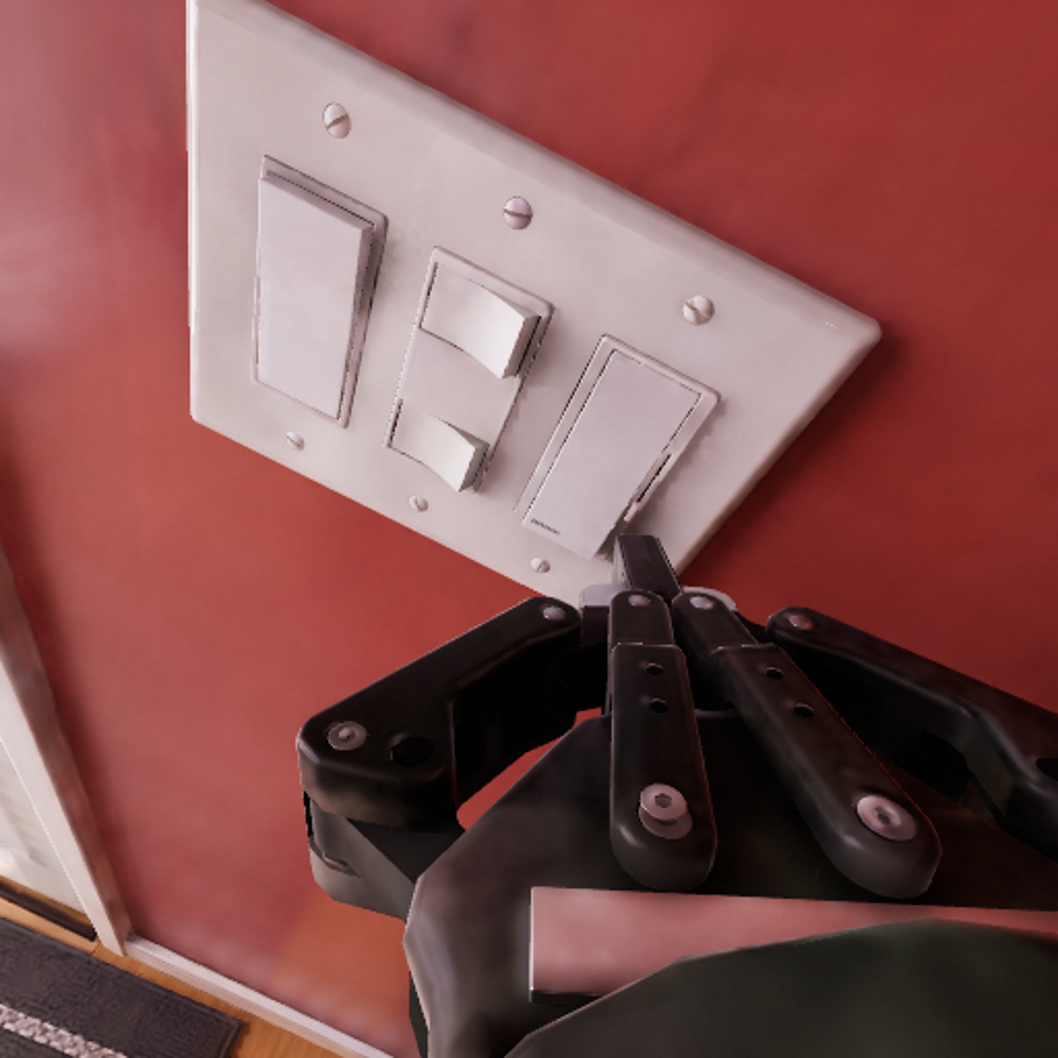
Let me know whether the light switch at <616, 447> exceeds 1 centimeter in width. (yes/no)
Yes.
I'm trying to tell which is farther from the camera, the light switch at <616, 447> or the light switch plate. Tell me briefly.
The light switch, it's more distant.
